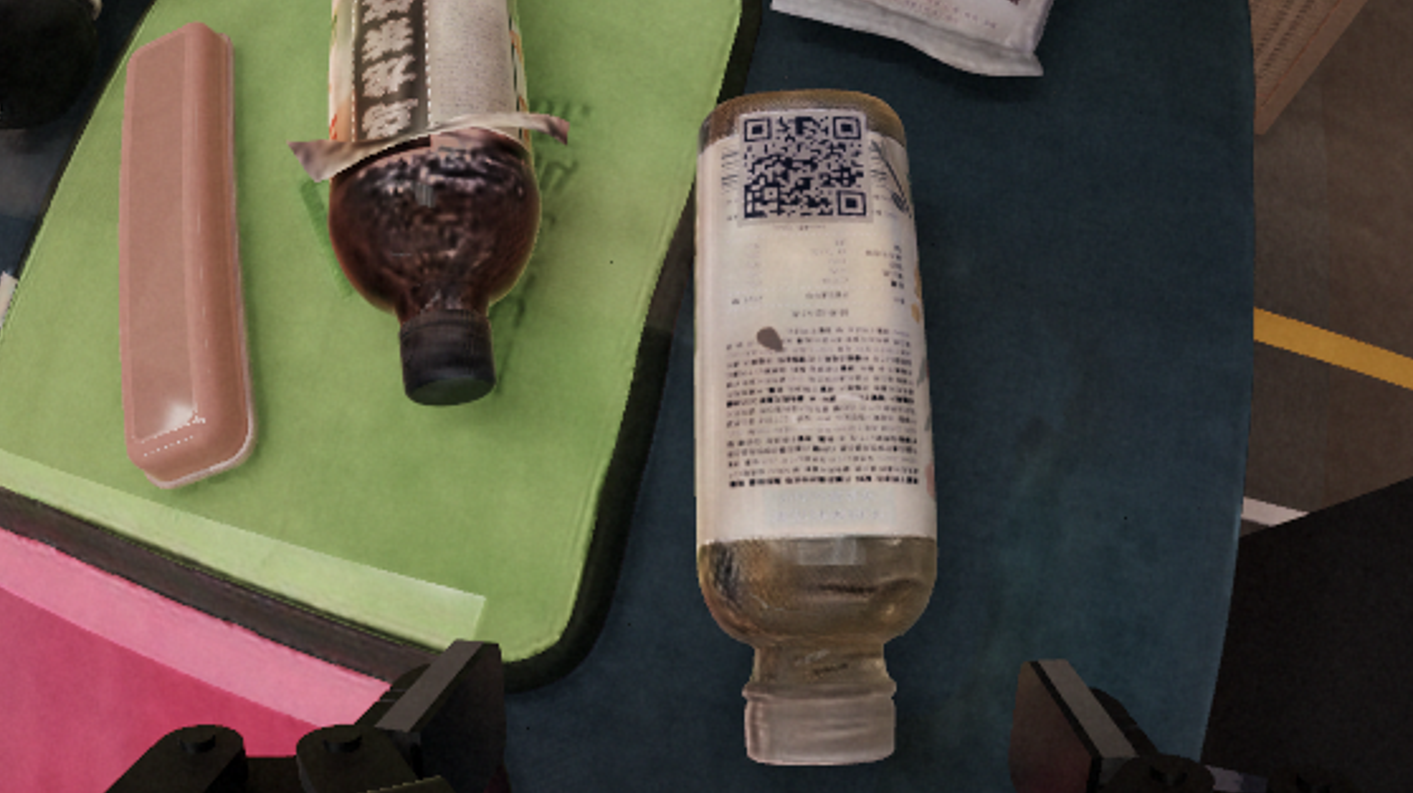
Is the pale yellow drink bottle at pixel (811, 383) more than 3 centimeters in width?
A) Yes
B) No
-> A
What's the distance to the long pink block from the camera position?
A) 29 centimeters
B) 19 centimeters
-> A
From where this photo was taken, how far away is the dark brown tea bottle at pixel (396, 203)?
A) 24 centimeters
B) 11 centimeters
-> A
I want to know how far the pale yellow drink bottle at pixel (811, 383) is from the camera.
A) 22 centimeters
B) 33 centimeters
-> A
